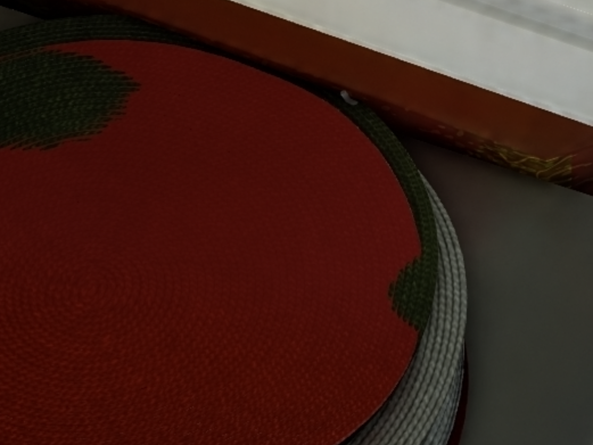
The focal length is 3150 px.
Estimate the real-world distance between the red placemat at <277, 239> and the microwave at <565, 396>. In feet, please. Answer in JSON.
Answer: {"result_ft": 0.6}
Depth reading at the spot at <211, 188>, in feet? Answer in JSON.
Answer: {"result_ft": 6.0}
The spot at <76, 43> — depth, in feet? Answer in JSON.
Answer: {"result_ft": 6.2}
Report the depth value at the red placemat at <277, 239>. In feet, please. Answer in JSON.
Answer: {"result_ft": 5.9}
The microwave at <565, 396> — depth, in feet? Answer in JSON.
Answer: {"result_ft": 5.7}
